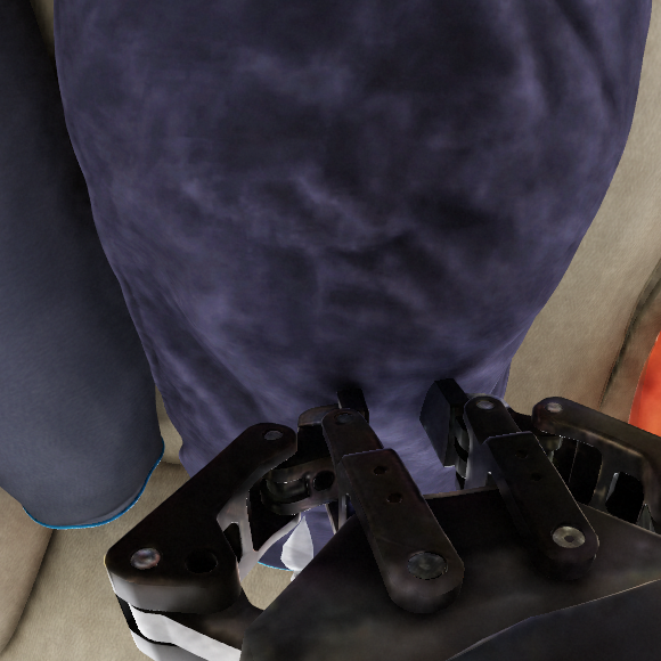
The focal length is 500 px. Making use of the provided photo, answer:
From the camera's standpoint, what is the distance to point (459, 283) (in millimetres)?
113

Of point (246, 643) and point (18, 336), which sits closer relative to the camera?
point (246, 643)

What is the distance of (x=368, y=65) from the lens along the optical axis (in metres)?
0.078

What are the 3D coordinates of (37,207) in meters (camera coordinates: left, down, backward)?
(0.134, -0.055, -0.198)

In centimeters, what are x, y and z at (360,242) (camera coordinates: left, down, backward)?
(-0.6, -1.8, -10.4)

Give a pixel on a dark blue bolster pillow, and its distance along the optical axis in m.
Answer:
(285, 234), 0.105 m

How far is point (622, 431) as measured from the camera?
10.9cm

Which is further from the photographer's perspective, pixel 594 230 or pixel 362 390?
pixel 594 230

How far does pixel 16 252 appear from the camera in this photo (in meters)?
0.193

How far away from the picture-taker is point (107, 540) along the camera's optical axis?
42.9cm

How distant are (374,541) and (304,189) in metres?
0.067

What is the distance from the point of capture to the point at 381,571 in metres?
0.076

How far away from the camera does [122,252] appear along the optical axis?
14.4 centimetres

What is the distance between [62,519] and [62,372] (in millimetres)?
153

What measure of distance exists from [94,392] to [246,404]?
0.469 feet

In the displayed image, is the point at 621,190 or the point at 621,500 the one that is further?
the point at 621,190

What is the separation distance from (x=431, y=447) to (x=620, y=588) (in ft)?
0.426

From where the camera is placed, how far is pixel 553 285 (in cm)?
13.4
